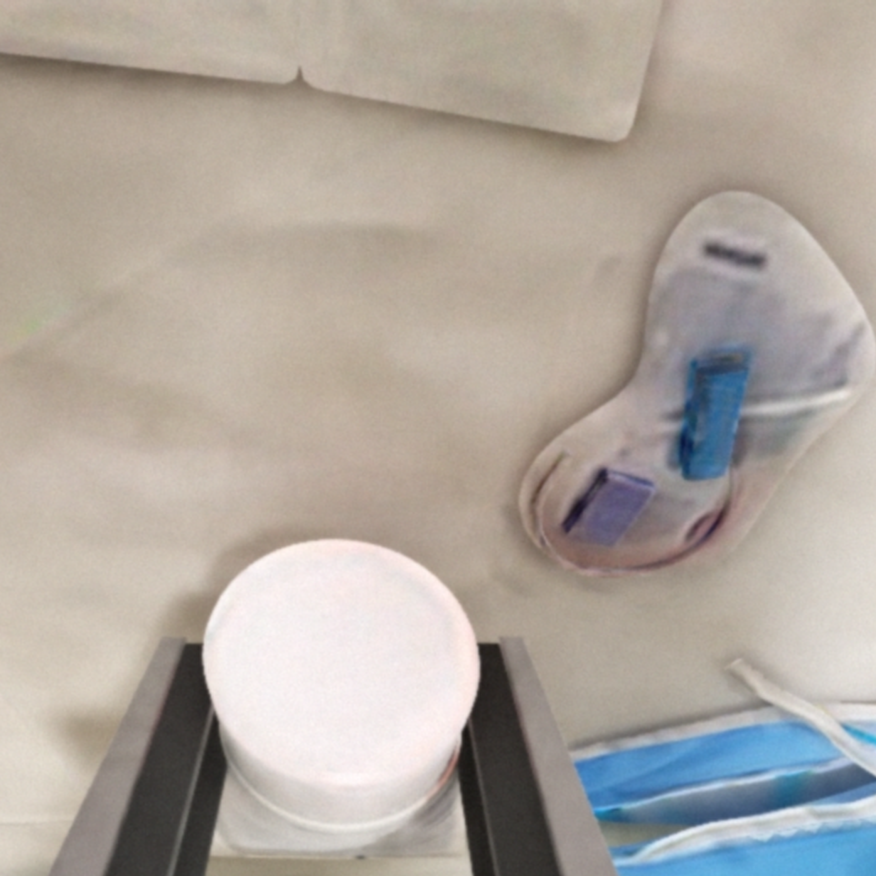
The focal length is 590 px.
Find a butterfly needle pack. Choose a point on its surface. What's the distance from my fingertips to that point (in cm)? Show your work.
Where the fingertips would meet: pixel (343, 674), depth: about 11.3 cm
Butterfly needle pack: pixel (639, 504), depth: about 14.7 cm
Ahead = object depth - fingertip depth = 14.7 - 11.3 = 3.4 cm
Right of the fingertips: about 7.3 cm
Down from the fingertips: about -3.1 cm
Straight-line distance = sqrt(ahead^2 + right^2 + down^2) = sqrt(3.4^2 + 7.3^2 + (-3.1)^2) = 8.6 cm
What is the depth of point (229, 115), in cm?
10.4
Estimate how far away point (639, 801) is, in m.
0.236
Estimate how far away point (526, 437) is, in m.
0.143
